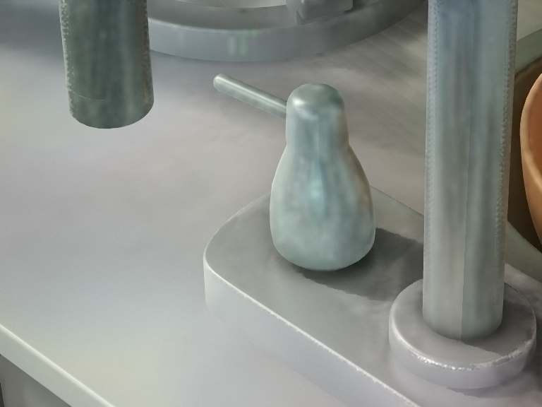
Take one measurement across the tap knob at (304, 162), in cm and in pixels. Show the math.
True size ≈ 4.7 cm
Edge pixels: (280, 98), (344, 267)
Size in the image = √((344 - 280)² + (267 - 98)²) = 181 px
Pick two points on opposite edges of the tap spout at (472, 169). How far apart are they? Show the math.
True size ≈ 1.9 cm
Edge pixels: (425, 168), (509, 170)
Size in the image = √((509 - 425)² + (170 - 168)²) = 84 px
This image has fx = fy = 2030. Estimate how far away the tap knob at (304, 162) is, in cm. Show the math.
Distance from the camera = focal length · true size / size in the image = 2030 · 4.7 / 181 = 52.7 cm
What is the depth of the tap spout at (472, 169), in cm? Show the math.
Distance from the camera = focal length · true size / size in the image = 2030 · 1.9 / 84 = 45.9 cm
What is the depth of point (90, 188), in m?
0.587
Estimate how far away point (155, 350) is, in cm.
53.3
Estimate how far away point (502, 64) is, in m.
0.449
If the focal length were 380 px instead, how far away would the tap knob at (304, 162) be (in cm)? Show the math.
Distance from the camera = focal length · true size / size in the image = 380 · 4.7 / 181 = 9.9 cm
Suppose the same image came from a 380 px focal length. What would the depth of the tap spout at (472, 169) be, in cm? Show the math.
Distance from the camera = focal length · true size / size in the image = 380 · 1.9 / 84 = 8.6 cm
